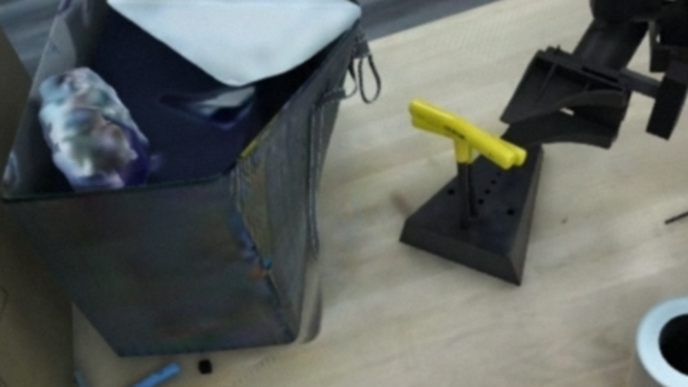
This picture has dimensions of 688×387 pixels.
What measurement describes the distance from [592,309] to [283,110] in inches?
16.55

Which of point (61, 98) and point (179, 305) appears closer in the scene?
point (61, 98)

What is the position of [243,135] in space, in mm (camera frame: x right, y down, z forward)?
(-101, -58, 945)

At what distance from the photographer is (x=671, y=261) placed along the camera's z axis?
1.062 m

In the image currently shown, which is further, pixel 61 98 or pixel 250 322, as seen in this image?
pixel 250 322

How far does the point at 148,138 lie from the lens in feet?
3.169

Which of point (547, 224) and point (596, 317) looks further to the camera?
point (547, 224)

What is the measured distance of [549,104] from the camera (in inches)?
37.73

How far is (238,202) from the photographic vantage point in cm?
87.0

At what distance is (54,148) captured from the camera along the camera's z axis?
34.33 inches

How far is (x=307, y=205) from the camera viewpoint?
1.049m

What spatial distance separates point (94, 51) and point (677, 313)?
0.686m

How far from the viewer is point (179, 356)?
1.085 meters

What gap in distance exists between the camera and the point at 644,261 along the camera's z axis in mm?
1067

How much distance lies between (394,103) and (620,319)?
421 mm

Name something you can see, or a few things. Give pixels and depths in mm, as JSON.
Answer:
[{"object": "white sheet", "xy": [292, 29], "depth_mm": 948}, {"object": "yellow handled hex key", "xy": [459, 125], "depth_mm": 944}]

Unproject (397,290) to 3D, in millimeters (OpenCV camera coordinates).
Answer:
(62, 113, 1093)

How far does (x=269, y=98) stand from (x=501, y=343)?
37.0 centimetres
